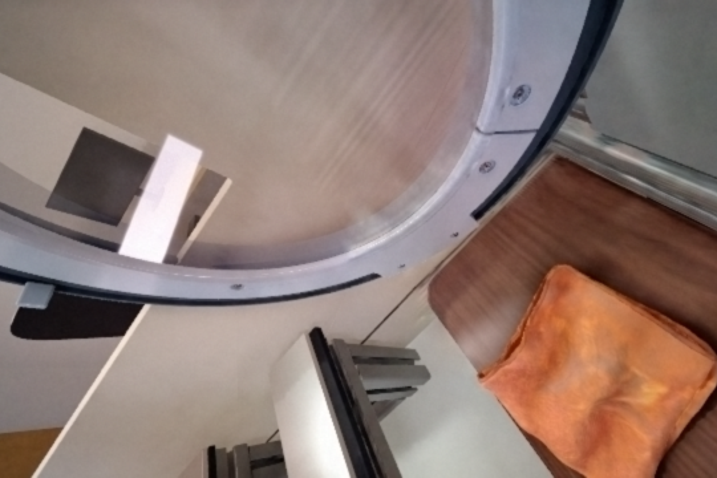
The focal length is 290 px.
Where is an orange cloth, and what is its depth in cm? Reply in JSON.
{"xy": [610, 381], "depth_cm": 15.7}
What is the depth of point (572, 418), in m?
0.164
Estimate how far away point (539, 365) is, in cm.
18.5
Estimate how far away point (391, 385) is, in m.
0.288
